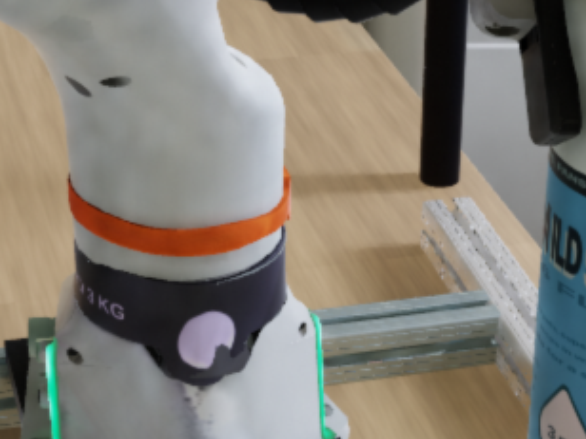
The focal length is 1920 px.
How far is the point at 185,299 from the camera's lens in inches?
38.04

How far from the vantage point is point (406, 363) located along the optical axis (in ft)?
4.06

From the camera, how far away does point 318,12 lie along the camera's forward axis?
2.375ft

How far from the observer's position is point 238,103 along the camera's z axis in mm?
932

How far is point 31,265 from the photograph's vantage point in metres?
1.38

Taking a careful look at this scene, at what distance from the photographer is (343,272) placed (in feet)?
4.49

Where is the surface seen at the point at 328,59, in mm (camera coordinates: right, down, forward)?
(32, -144, 1736)

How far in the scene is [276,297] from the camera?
1008mm

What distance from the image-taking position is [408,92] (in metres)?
1.67

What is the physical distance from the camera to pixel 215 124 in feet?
3.05

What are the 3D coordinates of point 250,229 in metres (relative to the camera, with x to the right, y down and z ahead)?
(-0.021, 0.005, 0.964)

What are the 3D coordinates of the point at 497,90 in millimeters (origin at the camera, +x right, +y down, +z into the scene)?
(214, -136, 2008)

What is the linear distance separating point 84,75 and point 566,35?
0.50 m

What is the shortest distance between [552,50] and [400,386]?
810mm
